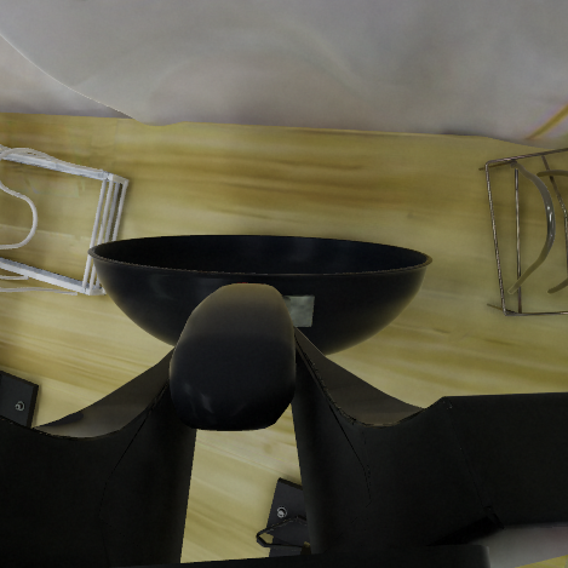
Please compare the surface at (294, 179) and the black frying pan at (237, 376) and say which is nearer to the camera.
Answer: The black frying pan at (237, 376).
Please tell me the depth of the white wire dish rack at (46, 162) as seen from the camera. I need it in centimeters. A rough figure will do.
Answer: ~61 cm.
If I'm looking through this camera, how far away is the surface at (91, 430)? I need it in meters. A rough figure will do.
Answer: ~0.06 m.
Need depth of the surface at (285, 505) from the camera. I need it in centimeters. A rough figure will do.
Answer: ~54 cm.
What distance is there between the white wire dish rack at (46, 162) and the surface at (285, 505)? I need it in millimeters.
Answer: ~590 mm.
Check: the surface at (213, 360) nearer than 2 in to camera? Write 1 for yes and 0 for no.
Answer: 0
